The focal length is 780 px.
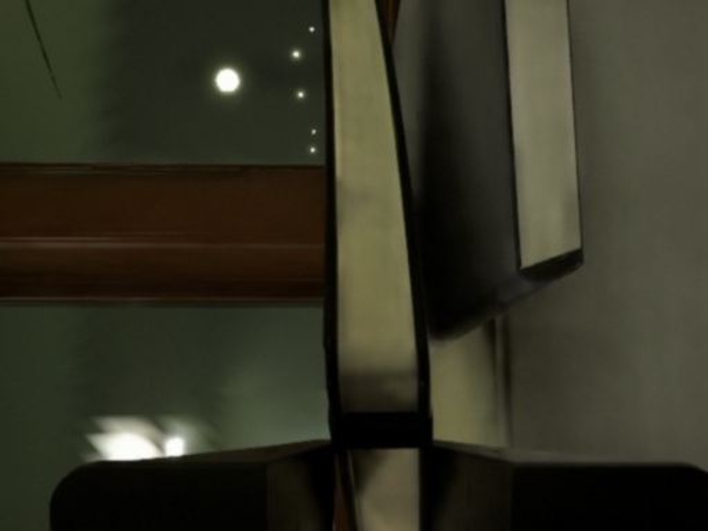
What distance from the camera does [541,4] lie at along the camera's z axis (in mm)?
133

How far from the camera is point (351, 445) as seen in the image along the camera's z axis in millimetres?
128

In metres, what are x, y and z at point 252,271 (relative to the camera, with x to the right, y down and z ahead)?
(-0.049, 0.003, 0.372)

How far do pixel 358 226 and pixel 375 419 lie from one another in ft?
0.12

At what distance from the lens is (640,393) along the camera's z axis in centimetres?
19.4

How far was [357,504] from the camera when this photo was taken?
0.480ft

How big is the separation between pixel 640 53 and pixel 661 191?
0.04 meters

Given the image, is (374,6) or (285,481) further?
(374,6)

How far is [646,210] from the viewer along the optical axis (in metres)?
0.20

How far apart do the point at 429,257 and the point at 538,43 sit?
0.348 feet

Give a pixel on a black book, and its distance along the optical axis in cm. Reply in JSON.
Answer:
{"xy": [365, 115], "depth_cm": 16.8}

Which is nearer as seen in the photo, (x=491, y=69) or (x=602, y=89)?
(x=491, y=69)

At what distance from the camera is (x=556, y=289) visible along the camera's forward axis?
0.649 ft

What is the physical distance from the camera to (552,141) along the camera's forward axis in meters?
0.13

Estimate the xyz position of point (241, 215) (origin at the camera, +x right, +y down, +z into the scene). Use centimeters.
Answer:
(-4.4, -2.0, 30.3)

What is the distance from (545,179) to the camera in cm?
12.8

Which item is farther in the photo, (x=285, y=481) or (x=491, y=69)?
(x=491, y=69)

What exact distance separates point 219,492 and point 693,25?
7.18 inches
